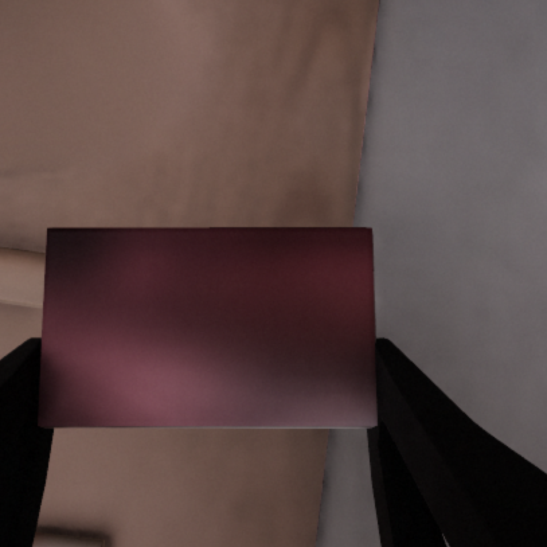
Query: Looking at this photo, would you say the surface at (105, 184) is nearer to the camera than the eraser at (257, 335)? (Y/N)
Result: N
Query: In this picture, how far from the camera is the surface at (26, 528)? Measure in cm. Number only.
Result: 10.6
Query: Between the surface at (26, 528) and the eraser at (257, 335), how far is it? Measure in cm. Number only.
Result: 4.9
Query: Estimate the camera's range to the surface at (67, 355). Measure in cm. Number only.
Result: 11.2
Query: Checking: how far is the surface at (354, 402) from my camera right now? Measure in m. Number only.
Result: 0.113
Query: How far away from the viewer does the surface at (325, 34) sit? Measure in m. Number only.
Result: 0.273
